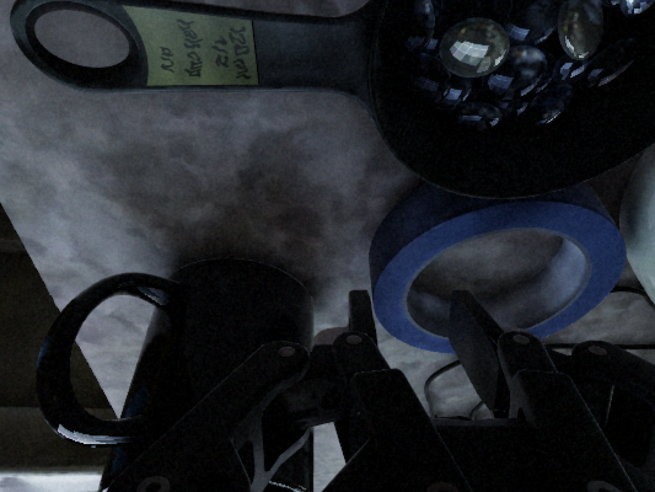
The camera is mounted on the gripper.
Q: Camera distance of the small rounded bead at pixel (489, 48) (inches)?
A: approximately 4.3 in
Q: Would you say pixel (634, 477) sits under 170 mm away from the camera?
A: yes
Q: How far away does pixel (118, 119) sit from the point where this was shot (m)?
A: approximately 0.154 m
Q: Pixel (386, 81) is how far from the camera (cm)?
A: approximately 13.0 cm
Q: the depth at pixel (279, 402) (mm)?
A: approximately 114 mm
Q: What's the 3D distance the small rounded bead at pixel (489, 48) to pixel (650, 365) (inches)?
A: approximately 3.5 in
